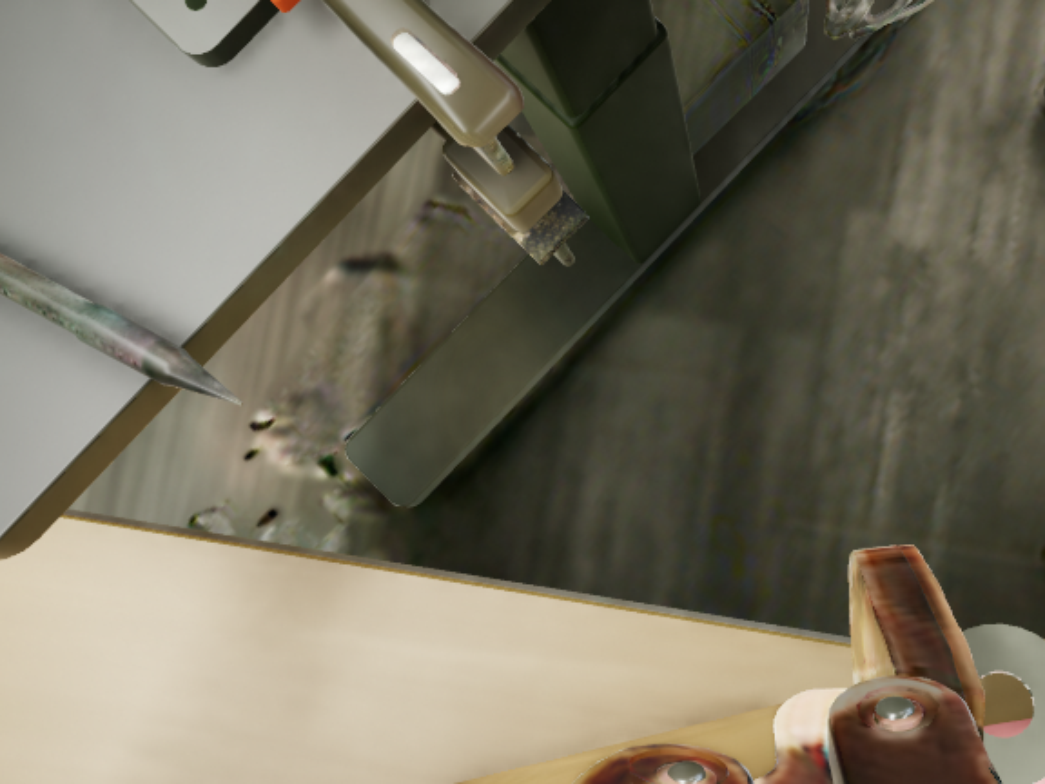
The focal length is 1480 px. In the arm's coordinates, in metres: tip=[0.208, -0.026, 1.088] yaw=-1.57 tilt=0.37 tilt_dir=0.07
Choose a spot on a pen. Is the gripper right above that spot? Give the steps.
Pen: at (171, 363)
Where the gripper would land: (791, 530)
Offset right in the image ≈ -0.174 m
Offset up in the image ≈ 0.061 m
Image right, in the arm's axes = (cos(yaw), sin(yaw)) = (cos(-1.57), sin(-1.57)) = (0.001, -1.000)
Image up, in the arm's axes = (-sin(yaw), cos(yaw)) = (1.000, 0.001)
Move = offset right * image right + offset up * image up = -0.174 * (0.001, -1.000) + 0.061 * (1.000, 0.001) = (0.061, 0.174) m
Target = tip + move = (0.208, -0.026) + (0.061, 0.174) = (0.269, 0.148) m
Length of the move = sqrt(0.061^2 + 0.174^2) = 0.184 m
Lined up (within 0.02 m)? 0.184 >= 0.02, so no
